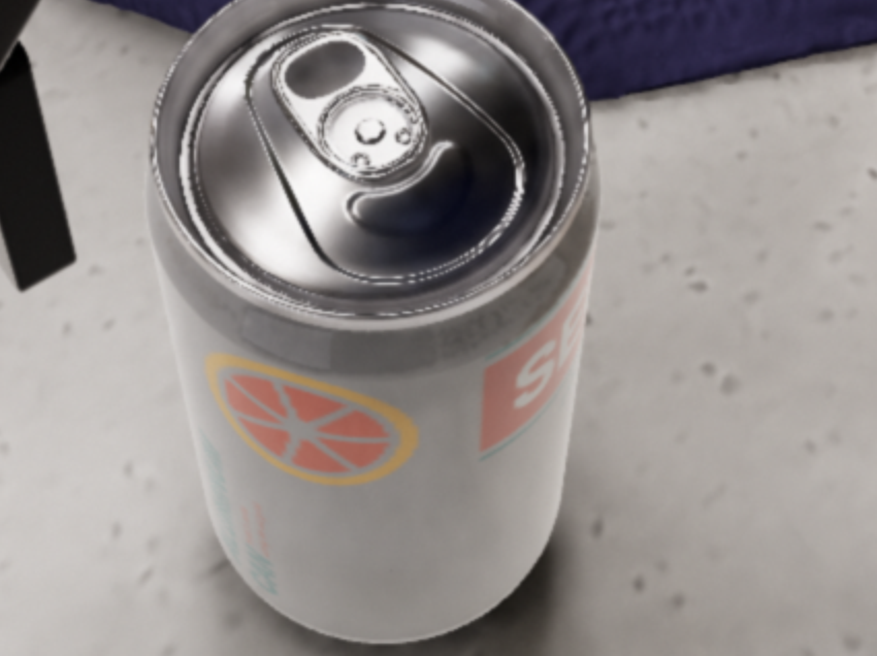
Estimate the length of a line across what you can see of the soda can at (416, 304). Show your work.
Real span ~ 5.4 cm
Edge pixels: (157, 272), (583, 326)
Span in pixels = sqrt((583 - 157)**2 + (326 - 272)**2) = 429 px
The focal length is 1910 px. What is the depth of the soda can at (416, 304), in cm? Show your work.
Depth = focal length * real span / span in pixels = 1910 * 5.4 / 429 = 24.0 cm
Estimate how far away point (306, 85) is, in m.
0.240
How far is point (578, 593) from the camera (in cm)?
30.5
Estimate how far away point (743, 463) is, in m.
0.318
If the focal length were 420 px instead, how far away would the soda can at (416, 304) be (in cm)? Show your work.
Depth = focal length * real span / span in pixels = 420 * 5.4 / 429 = 5.3 cm
